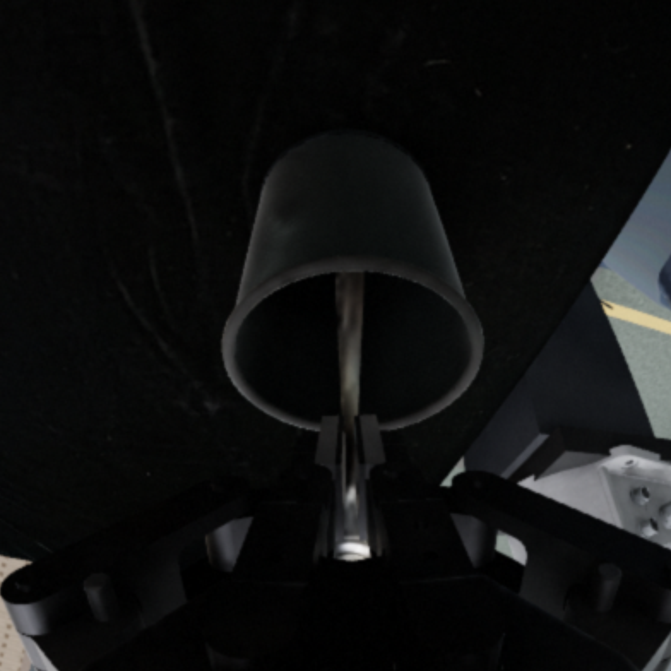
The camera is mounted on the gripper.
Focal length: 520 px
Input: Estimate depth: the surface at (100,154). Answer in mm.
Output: Maybe 218mm.
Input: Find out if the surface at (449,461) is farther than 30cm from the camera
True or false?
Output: true
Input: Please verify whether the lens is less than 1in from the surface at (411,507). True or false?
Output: false
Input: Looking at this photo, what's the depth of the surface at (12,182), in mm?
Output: That's 224mm.
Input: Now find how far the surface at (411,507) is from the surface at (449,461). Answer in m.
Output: Looks like 0.348m.
